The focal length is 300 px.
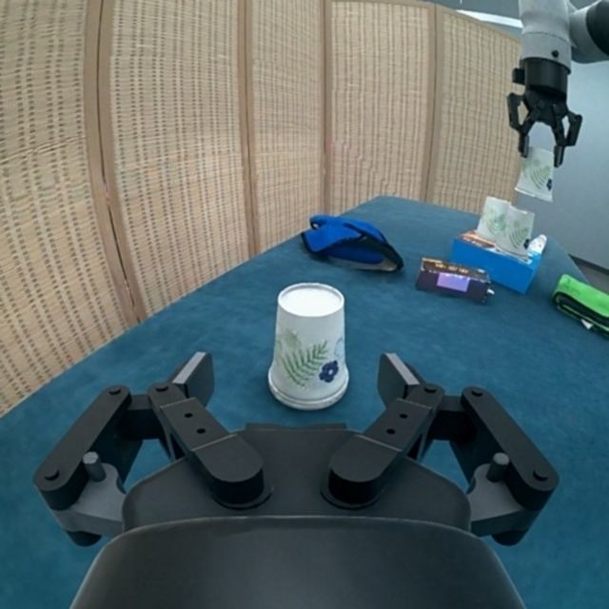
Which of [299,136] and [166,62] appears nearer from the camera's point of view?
[166,62]

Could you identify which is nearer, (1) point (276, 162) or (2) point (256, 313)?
(2) point (256, 313)

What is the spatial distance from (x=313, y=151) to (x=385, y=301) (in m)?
1.013

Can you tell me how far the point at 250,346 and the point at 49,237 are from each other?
48.8cm

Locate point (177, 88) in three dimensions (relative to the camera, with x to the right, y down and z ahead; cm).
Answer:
(-31.7, -53.8, 56.1)

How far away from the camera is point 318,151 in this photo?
3.927ft

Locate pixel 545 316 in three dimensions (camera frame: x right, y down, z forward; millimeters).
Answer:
(380, 19, 363)

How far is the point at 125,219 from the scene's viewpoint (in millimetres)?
578

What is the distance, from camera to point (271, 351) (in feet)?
0.994

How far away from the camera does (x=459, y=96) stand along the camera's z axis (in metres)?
1.009

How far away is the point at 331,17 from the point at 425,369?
147.7 cm

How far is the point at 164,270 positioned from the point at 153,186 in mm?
222

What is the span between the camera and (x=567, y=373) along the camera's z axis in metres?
0.255

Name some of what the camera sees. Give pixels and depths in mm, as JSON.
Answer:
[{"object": "green cloth", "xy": [589, 299], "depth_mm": 359}, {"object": "paper cup", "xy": [308, 330], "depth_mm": 207}, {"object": "blue cloth", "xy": [351, 247], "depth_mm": 484}]

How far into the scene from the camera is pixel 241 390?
256 millimetres

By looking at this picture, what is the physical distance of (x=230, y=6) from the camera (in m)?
0.550

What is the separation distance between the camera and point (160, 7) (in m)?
0.398

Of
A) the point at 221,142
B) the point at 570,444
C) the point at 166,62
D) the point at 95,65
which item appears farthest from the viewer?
the point at 221,142
